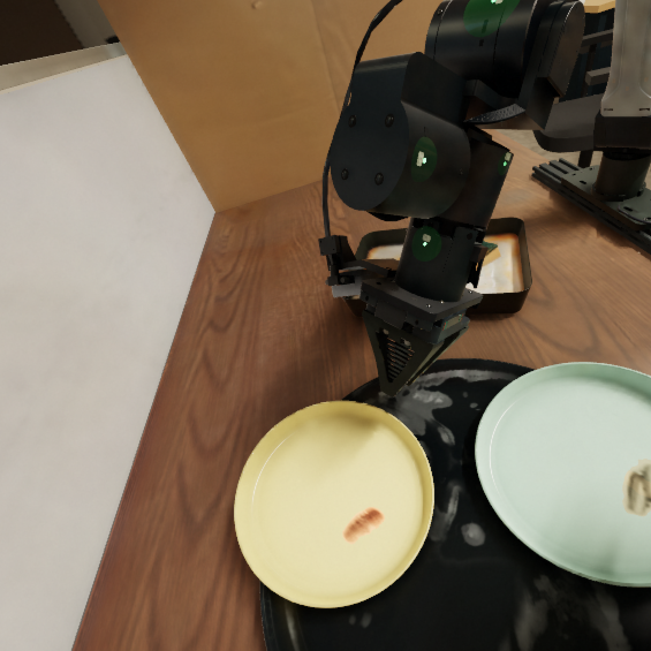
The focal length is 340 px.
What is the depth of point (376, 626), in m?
0.27
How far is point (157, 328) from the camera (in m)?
0.57
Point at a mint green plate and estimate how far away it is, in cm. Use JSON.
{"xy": [626, 437], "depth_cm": 30.1}
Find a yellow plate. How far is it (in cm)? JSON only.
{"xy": [322, 549], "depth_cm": 30.5}
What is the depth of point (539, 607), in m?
0.26
